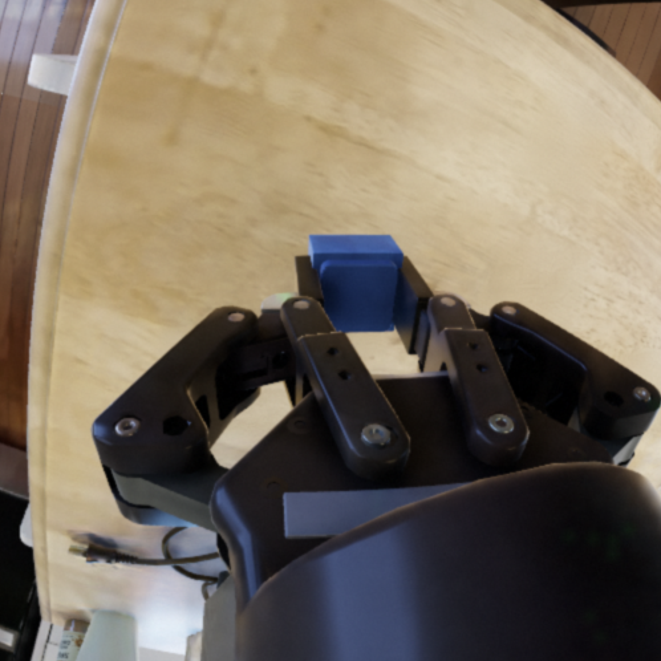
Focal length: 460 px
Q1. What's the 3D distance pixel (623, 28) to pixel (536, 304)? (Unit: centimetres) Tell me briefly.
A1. The Euclidean distance from pixel (623, 28) to pixel (536, 304) measures 130.4 cm.

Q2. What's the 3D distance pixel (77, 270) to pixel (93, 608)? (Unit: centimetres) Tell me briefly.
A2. The Euclidean distance from pixel (77, 270) to pixel (93, 608) measures 44.6 cm.

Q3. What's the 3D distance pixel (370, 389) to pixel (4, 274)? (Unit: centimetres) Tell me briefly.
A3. The Euclidean distance from pixel (370, 389) to pixel (4, 274) measures 139.3 cm.

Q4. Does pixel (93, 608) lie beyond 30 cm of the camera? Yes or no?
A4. Yes

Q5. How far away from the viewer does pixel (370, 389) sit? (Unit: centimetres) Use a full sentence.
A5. Relative to the camera, pixel (370, 389) sits at a depth of 9.2 cm.

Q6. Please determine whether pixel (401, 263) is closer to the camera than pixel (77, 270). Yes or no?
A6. Yes

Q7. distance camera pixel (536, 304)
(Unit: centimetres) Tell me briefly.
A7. Pixel (536, 304) is at a depth of 26.1 cm.

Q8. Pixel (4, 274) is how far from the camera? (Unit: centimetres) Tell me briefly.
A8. The image puts pixel (4, 274) at a depth of 109.4 cm.

